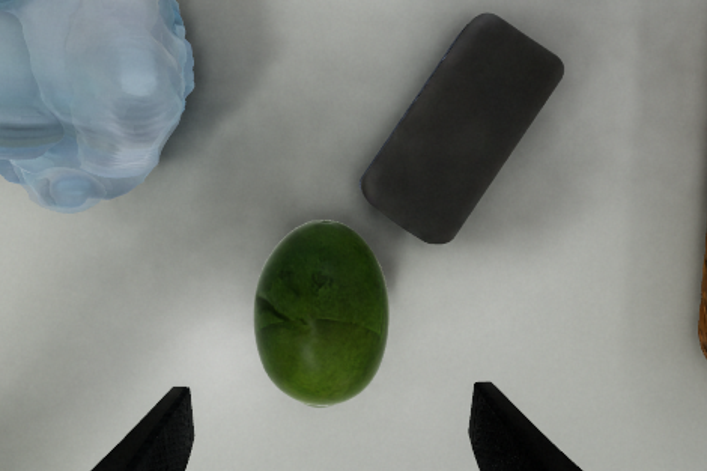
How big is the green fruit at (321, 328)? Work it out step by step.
Actual size ≈ 7.8 cm
Opposite edges: (321, 219), (321, 407)
Size in pixels = 407 − 219 = 188 px
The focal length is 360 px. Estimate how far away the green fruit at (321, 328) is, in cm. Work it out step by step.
Depth = focal length × actual size ÷ size in pixels = 360 × 7.8 ÷ 188 = 14.9 cm
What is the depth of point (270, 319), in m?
0.149
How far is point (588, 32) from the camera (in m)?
0.201
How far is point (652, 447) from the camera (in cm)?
21.1
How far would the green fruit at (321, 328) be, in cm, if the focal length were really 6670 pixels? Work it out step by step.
Depth = focal length × actual size ÷ size in pixels = 6670 × 7.8 ÷ 188 = 276.7 cm
